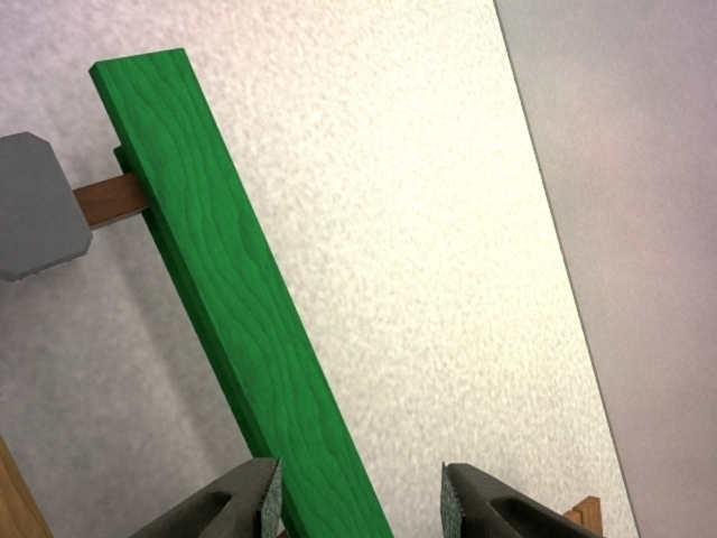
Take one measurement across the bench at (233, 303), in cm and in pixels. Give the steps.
Physical size ~ 2.9 cm
Edge pixels: (191, 322), (284, 282)
Size in the image = sqrt((284 - 191)**2 + (322 - 282)**2) = 101 px
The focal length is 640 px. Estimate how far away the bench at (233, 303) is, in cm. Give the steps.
Distance from the camera = focal length * physical size / size in the image = 640 * 2.9 / 101 = 18.4 cm
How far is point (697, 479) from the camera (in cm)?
38.4
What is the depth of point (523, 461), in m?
0.352
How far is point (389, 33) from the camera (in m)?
0.335
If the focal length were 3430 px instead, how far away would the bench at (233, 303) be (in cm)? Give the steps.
Distance from the camera = focal length * physical size / size in the image = 3430 * 2.9 / 101 = 98.5 cm
